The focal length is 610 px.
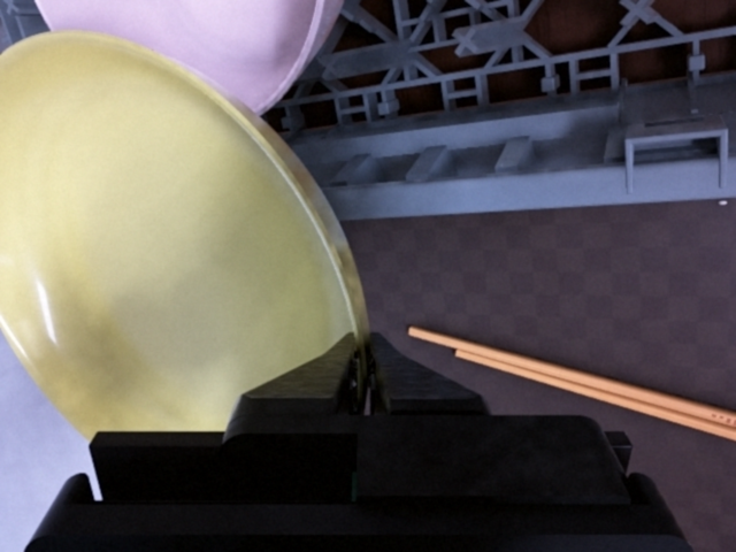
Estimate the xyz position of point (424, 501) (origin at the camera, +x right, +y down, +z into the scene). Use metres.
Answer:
(0.009, 0.035, 0.095)

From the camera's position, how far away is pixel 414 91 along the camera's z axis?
1.055 feet

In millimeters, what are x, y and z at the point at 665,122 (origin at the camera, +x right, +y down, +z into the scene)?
(101, -52, 206)

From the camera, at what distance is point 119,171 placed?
0.227 meters

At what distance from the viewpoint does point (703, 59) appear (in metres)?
0.245

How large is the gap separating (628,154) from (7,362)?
417 mm

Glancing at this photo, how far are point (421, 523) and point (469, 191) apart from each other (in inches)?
6.03

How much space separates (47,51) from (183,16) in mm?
73

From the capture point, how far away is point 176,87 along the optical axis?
0.635 feet

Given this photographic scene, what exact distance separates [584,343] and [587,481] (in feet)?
0.817

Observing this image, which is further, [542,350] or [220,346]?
[542,350]

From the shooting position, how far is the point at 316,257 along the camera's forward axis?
0.199 meters

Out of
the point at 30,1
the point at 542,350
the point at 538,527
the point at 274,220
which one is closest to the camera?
the point at 538,527

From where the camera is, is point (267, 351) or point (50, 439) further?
point (50, 439)

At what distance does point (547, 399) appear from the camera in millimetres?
354

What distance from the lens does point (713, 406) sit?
0.312 metres

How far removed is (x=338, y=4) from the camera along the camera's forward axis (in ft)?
0.651

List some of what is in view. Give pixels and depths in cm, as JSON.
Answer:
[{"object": "grey dishwasher rack", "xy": [684, 142], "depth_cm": 20.0}]
